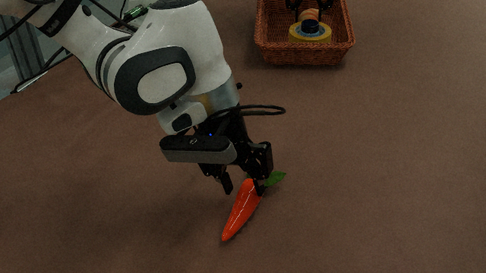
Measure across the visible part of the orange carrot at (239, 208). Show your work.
Physical size ≈ 3.3 cm
Edge pixels: (233, 206), (250, 214)
Apparent size = √((250 - 233)² + (214 - 206)²) = 19 px
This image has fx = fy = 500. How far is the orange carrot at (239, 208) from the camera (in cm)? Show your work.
Distance from the camera = focal length · physical size / apparent size = 500 · 3.3 / 19 = 86.8 cm
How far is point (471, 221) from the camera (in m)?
0.860
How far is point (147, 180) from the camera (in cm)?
95.7
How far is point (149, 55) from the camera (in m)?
0.655
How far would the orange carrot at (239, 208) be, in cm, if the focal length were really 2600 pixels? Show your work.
Distance from the camera = focal length · physical size / apparent size = 2600 · 3.3 / 19 = 451.6 cm
